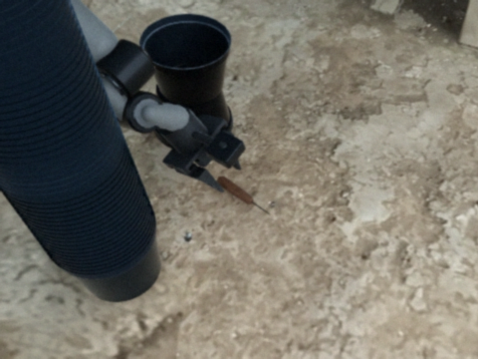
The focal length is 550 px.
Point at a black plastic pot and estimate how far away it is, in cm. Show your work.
Position in the image: (198, 41)
Endpoints: (185, 13), (185, 104)
Size in pixels = 104 - 13 = 91 px
Actual size ≈ 15.8 cm
Distance = focal length × actual size / size in pixels = 550 × 15.8 / 91 = 95.5 cm
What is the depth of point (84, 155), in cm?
56.6
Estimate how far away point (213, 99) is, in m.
0.952
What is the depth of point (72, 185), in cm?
58.0
